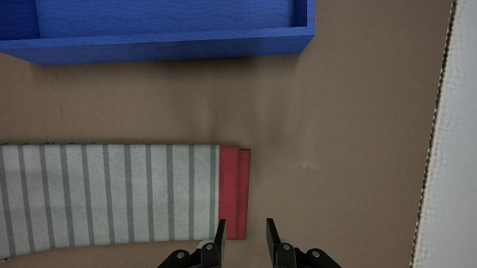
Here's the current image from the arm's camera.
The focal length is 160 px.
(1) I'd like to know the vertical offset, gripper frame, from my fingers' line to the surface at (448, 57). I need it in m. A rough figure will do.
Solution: up: 0.19 m
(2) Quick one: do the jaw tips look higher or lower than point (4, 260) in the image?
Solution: higher
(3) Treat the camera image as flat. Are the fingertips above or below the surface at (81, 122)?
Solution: below
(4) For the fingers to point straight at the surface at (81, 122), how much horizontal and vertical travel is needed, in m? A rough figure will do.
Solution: left: 0.21 m / up: 0.11 m
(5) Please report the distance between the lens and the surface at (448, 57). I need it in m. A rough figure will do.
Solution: 0.20 m
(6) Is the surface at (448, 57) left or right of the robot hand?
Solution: right
